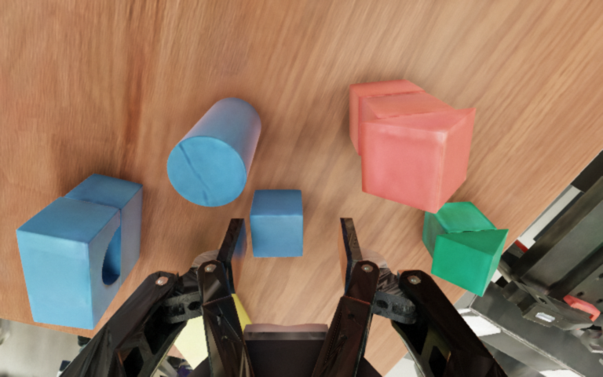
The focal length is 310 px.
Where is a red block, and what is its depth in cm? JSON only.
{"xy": [412, 149], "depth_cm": 9.9}
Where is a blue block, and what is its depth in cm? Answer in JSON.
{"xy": [62, 290], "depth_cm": 14.7}
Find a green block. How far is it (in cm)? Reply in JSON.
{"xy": [467, 271], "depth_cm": 16.7}
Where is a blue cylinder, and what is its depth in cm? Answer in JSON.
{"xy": [224, 168], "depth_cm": 11.4}
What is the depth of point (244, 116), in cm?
14.3
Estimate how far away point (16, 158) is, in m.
0.176
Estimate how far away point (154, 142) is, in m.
0.173
